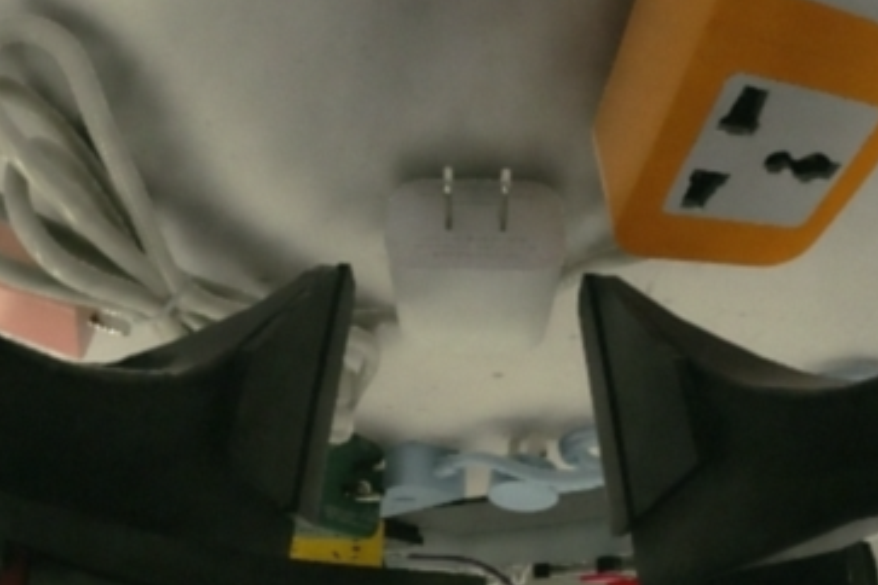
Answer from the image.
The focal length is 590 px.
I'm trying to tell which is farther from the camera, the light blue power strip located at [424, 465] or the white plug charger located at [477, 293]. Reply in plain English.
Answer:
My answer is the light blue power strip.
Teleop here, how wide is the white plug charger located at [477, 293] so I can set the jaws? Reply in plain English.
Answer:
Just about 0.040 m.
